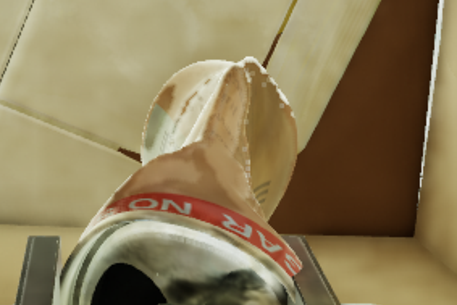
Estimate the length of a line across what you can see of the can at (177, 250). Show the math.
Actual size ≈ 4.4 cm
Edge pixels: (72, 250), (291, 250)
Size in the image = 291 - 72 = 219 px
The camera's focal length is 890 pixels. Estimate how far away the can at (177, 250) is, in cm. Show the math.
Distance from the camera = focal length * actual size / size in the image = 890 * 4.4 / 219 = 17.9 cm
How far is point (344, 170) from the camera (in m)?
0.43
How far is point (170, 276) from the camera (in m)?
0.18
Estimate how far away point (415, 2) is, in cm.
41.2
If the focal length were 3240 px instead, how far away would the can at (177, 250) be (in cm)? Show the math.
Distance from the camera = focal length * actual size / size in the image = 3240 * 4.4 / 219 = 65.1 cm
